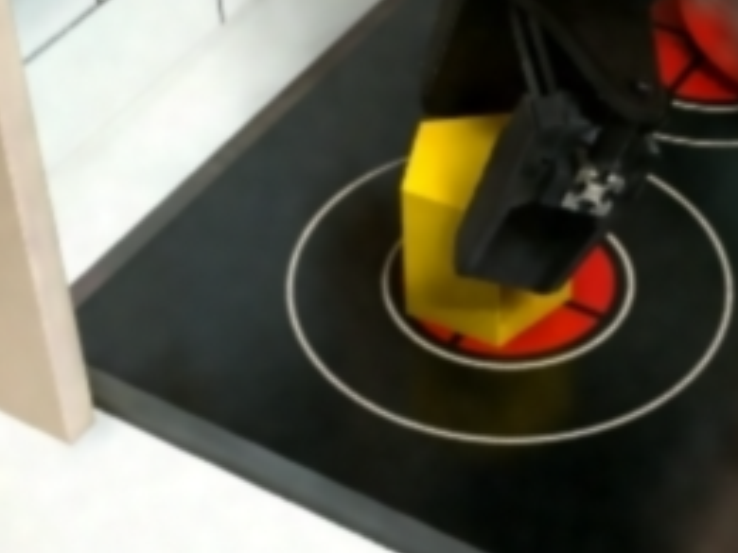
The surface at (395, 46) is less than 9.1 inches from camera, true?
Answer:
nope
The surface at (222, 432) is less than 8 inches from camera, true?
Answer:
nope
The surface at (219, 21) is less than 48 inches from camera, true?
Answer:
yep
